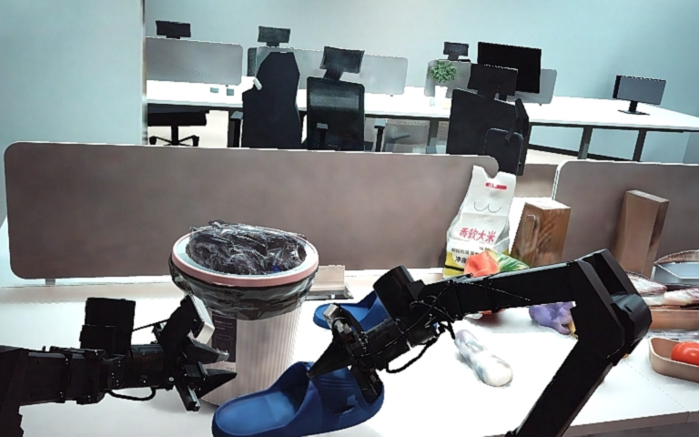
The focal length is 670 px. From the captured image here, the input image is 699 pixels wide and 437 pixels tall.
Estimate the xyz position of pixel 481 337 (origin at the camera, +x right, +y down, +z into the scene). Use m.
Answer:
(0.301, 0.270, 1.514)

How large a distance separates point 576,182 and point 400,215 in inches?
21.10

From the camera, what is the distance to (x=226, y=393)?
1147mm

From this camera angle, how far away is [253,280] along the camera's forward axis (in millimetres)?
1053

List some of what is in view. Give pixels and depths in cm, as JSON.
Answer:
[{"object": "rice bag", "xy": [483, 211], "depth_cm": 173.8}, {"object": "beige tray", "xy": [692, 372], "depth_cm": 140.7}, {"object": "black garbage bag", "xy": [278, 296], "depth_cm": 108.5}]

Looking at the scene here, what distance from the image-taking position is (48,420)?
108.3 cm

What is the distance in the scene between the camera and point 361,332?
0.993 meters

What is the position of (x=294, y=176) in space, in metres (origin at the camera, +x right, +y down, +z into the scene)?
(-0.134, -0.103, 1.626)

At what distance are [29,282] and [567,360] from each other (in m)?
1.238

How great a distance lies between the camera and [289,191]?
1.636m

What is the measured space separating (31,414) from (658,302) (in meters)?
1.414

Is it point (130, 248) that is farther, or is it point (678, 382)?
point (130, 248)

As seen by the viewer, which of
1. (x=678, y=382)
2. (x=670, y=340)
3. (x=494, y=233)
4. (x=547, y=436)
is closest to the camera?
(x=547, y=436)

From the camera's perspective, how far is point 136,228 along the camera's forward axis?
1.553 meters

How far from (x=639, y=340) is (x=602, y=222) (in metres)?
1.224

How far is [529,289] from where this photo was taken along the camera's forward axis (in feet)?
2.809

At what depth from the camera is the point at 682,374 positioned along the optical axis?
1.416 m

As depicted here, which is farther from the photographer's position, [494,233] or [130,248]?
[494,233]
